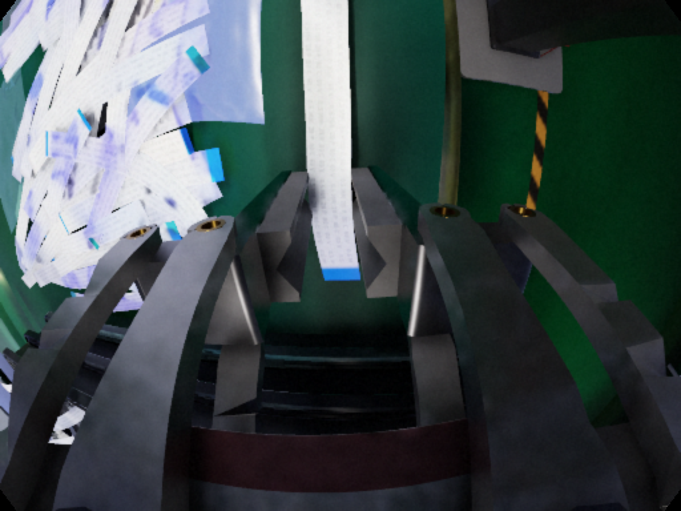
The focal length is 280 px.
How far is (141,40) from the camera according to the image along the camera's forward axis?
0.290 feet

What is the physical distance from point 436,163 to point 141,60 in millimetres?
157

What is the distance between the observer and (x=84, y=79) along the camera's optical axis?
0.09 metres

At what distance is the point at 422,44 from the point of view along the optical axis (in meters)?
0.10

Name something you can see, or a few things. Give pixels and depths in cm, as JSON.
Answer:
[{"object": "plastic bag", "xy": [224, 93], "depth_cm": 11.0}, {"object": "white flat cable", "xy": [104, 67], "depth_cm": 9.0}]

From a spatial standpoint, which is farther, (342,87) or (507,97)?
(507,97)

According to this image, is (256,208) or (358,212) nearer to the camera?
(256,208)

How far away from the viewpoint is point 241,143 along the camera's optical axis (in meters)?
0.12

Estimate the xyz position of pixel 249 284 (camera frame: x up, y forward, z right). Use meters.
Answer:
(-0.006, 0.053, -0.018)

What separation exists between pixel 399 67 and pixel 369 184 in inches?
2.43

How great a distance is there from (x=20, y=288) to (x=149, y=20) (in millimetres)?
408

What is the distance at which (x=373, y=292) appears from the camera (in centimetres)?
6.9

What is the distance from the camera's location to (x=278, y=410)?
121mm

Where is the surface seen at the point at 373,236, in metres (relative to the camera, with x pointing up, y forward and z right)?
(0.004, 0.061, 0.007)

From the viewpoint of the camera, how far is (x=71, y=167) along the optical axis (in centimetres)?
11.3

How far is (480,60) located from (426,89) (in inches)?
35.42

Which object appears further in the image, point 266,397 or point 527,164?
point 527,164

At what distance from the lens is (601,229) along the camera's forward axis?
95.5 cm
